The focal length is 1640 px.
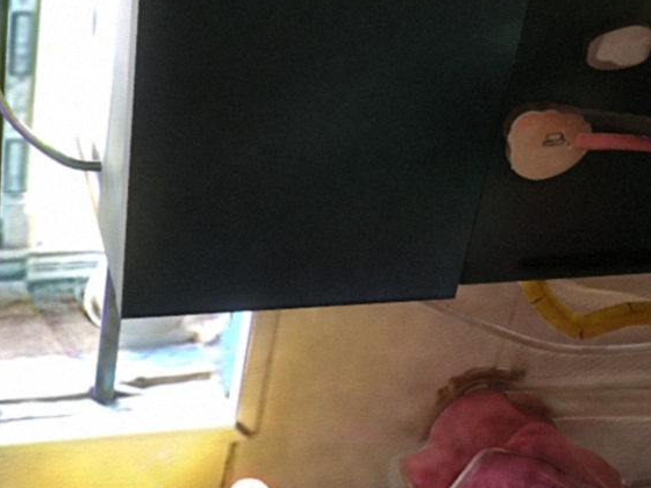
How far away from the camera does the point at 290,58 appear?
2.564 ft

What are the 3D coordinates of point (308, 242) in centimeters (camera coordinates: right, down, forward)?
(-0.9, -0.1, 86.7)

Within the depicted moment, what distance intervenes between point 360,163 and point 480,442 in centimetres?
44.4

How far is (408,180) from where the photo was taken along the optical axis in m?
0.856

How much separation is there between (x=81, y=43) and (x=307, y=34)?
202 mm

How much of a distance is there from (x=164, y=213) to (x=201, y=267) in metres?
0.046

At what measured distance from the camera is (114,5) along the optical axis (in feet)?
2.739

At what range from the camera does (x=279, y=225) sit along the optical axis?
0.854 m

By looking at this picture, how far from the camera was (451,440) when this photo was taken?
1.248 meters

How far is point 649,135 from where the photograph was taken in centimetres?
82.2

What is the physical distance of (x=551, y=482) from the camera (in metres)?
1.176

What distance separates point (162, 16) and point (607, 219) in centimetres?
30.1

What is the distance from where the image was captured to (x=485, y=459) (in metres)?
1.188

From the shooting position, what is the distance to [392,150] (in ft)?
2.751

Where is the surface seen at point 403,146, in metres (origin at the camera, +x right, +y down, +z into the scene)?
(0.040, -0.049, 0.839)

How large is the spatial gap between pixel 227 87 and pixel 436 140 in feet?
0.395

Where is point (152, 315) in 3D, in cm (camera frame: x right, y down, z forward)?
(-9.2, 3.8, 87.3)
